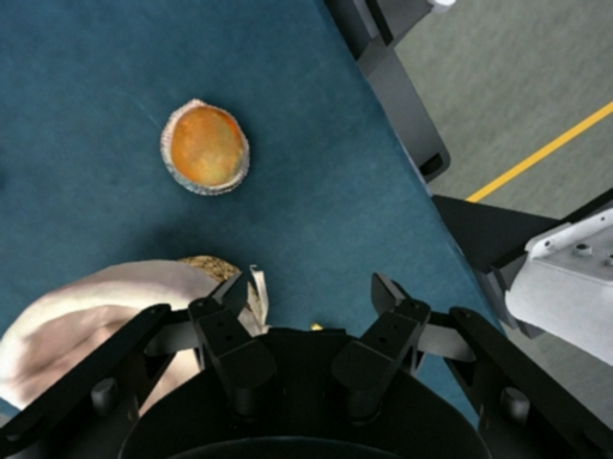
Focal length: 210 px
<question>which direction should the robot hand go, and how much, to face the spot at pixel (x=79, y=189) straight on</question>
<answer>Left: 0.263 metres, up: 0.066 metres</answer>
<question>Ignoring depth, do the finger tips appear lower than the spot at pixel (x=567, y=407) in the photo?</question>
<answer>No</answer>
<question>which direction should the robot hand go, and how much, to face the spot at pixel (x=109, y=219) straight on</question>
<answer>Left: 0.241 metres, up: 0.031 metres</answer>
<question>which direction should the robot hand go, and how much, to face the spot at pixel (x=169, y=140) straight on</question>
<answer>Left: 0.147 metres, up: 0.116 metres</answer>
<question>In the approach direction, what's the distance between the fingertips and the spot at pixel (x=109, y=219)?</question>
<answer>0.100 metres</answer>
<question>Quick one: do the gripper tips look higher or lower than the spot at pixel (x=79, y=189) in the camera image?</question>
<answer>Lower</answer>
